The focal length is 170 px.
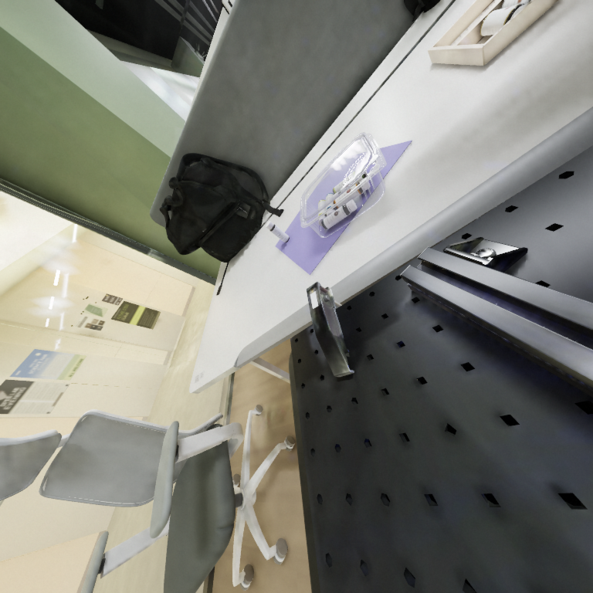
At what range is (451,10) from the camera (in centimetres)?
42.5

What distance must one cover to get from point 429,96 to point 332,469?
0.644 m

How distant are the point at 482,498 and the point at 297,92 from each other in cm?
101.2

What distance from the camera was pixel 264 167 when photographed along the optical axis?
2.574 ft

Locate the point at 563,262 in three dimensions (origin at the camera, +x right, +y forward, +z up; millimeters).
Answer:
(163, 106, 21)

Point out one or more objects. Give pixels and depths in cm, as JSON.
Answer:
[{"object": "white bottle", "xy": [496, 18], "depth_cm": 28.0}, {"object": "wooden tray", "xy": [479, 52], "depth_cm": 28.0}, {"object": "clear plastic container", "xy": [360, 157], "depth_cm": 31.6}, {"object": "black bag", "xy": [201, 188], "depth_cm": 67.4}, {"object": "chair", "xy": [194, 529], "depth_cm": 72.2}, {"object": "purple mat", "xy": [299, 243], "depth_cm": 48.6}]

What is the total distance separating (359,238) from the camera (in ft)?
1.093

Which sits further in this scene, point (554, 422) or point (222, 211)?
point (222, 211)

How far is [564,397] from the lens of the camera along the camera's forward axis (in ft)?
0.291

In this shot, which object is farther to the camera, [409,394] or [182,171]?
[182,171]

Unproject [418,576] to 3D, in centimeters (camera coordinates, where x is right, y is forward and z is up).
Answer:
(6.9, 9.9, -15.9)

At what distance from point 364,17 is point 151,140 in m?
1.503

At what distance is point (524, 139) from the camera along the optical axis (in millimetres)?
207

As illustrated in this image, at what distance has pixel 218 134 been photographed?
2.256 ft

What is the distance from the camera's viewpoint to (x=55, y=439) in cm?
68.3

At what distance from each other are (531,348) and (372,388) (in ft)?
0.329

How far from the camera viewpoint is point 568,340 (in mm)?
78

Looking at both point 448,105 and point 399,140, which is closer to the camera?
point 448,105
